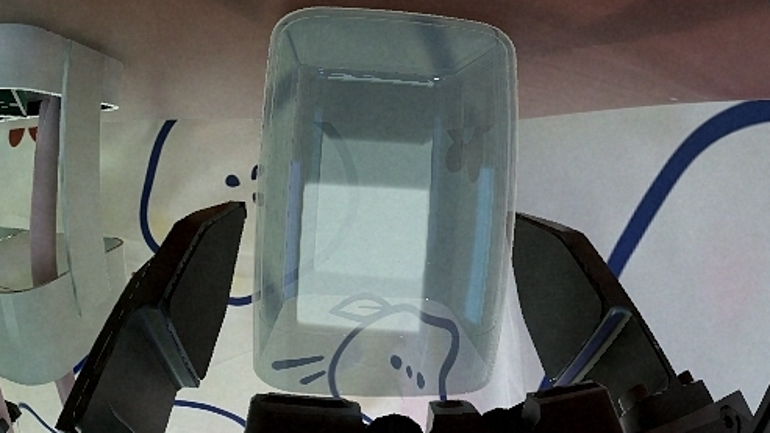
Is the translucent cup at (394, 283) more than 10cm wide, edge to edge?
No.
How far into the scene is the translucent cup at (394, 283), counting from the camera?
That's 8.4cm.
